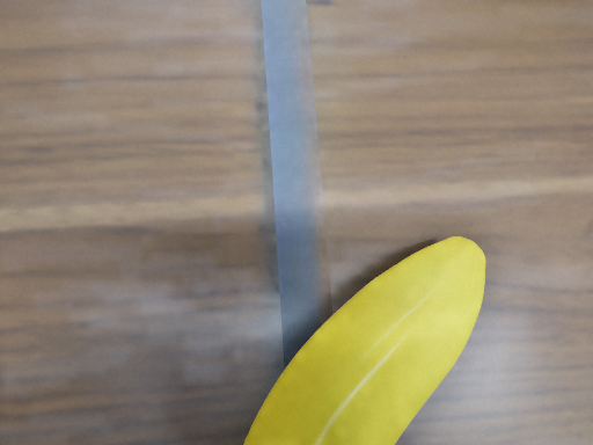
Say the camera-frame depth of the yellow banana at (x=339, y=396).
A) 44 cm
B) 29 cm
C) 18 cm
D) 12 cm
D) 12 cm
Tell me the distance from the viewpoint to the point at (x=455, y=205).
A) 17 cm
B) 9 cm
A) 17 cm
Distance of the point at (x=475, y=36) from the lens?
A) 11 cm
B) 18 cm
B) 18 cm
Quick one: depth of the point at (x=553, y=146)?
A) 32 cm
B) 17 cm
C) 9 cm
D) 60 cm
B) 17 cm
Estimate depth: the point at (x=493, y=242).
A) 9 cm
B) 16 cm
B) 16 cm
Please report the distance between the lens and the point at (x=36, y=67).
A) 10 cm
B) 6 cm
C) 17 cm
C) 17 cm
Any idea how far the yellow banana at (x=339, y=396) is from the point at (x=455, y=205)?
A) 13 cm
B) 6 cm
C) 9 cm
C) 9 cm
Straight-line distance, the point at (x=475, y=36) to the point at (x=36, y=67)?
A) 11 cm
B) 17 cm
B) 17 cm
